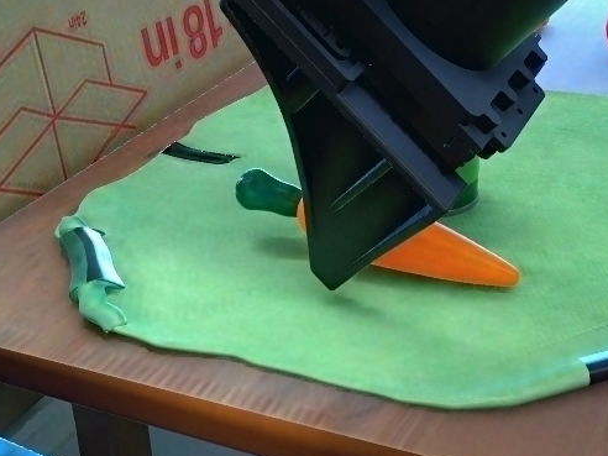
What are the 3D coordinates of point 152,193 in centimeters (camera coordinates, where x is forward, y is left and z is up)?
(49.3, 7.0, 1.6)

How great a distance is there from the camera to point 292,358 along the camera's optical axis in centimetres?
36.7

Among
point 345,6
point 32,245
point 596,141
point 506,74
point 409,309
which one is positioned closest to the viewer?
point 345,6

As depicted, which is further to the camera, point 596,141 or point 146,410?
point 596,141

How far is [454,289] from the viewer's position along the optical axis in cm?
40.5

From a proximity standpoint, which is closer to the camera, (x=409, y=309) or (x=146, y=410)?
(x=146, y=410)

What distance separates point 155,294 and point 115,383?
0.054 metres

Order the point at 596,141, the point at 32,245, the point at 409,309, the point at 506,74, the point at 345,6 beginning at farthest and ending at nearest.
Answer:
the point at 596,141, the point at 32,245, the point at 409,309, the point at 506,74, the point at 345,6

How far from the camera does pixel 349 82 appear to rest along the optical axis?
33.3 cm

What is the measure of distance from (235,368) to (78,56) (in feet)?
0.736

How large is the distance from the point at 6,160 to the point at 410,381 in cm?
23.1

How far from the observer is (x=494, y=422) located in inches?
13.22

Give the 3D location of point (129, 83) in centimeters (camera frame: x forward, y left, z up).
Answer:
(56.2, 9.3, 7.7)

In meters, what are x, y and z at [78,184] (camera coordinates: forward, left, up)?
(0.510, 0.108, 0.021)

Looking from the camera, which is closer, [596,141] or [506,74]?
[506,74]

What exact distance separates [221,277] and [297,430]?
99 millimetres

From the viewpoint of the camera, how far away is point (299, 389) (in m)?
0.355

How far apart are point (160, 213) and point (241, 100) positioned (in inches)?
5.35

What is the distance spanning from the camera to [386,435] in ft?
1.090

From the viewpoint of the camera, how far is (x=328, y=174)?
0.375 metres

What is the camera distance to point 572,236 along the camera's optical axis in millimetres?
439

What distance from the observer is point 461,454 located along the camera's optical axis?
12.71 inches
